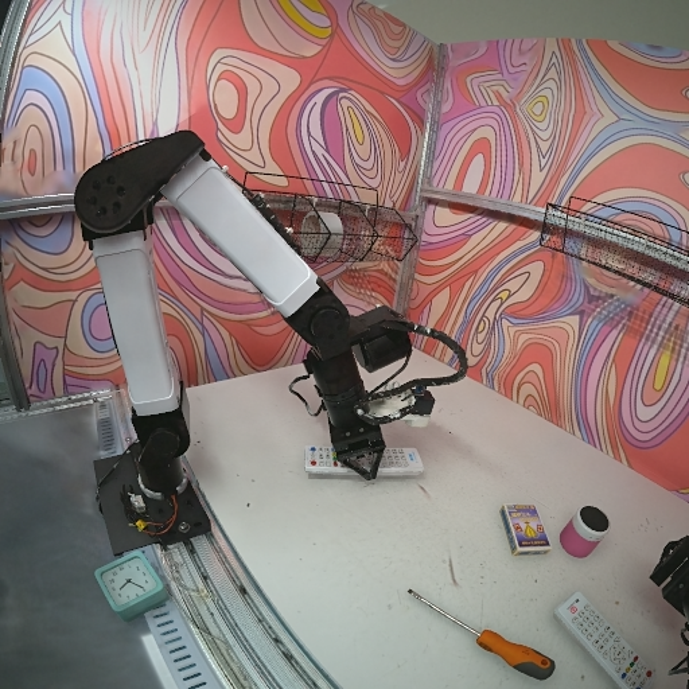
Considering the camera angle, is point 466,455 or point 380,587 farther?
point 466,455

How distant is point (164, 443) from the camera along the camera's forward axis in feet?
1.15

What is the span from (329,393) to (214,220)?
241mm

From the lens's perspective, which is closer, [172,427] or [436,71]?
[172,427]

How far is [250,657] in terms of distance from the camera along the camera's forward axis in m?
0.24

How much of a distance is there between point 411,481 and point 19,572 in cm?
56.8

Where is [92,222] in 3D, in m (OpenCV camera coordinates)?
(-0.215, -0.104, 0.232)

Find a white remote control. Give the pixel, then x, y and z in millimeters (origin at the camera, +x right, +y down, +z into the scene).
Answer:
[400, 463], at (83, 177, 496)

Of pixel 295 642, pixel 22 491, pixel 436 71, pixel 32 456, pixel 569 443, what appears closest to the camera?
pixel 295 642

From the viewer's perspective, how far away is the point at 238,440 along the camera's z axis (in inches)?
21.27

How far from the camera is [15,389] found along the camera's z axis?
45.0 cm

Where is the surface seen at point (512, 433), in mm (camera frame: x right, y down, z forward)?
(347, 185, 654)

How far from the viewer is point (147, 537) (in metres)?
0.34

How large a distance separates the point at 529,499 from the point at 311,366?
1.359 ft

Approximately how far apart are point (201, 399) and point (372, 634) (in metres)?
0.50

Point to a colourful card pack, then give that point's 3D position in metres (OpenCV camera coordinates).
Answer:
(528,517), at (0.268, 0.253, 0.421)

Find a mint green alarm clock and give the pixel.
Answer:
(127, 599)

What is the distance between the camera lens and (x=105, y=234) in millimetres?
250

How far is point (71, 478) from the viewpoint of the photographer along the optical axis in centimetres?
38.0

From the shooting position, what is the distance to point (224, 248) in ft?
1.02
